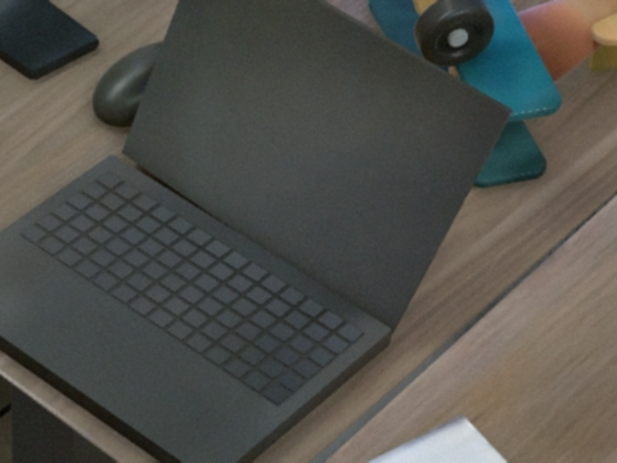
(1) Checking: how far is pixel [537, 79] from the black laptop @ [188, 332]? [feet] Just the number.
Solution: 1.2
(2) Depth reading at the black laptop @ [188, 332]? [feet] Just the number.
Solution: 6.5
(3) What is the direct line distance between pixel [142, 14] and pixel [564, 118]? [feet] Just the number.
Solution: 1.3
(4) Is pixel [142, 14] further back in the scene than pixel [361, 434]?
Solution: Yes
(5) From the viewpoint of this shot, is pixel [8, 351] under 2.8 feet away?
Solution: No
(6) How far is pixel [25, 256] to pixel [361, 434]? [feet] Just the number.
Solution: 1.1
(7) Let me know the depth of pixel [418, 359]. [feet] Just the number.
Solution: 6.5
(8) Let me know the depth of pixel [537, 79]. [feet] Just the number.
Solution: 6.9
